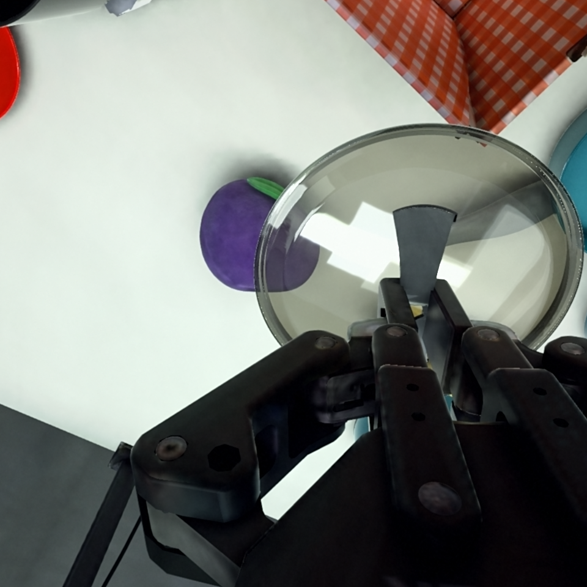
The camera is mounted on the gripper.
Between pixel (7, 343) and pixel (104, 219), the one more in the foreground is pixel (104, 219).
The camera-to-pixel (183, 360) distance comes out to 45.4 cm.
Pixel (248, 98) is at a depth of 31.4 cm.
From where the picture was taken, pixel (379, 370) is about 10.4 cm away.
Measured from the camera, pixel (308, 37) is 29.1 cm away.
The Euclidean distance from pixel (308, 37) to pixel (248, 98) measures 5.2 cm.
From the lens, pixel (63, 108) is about 33.0 cm away.
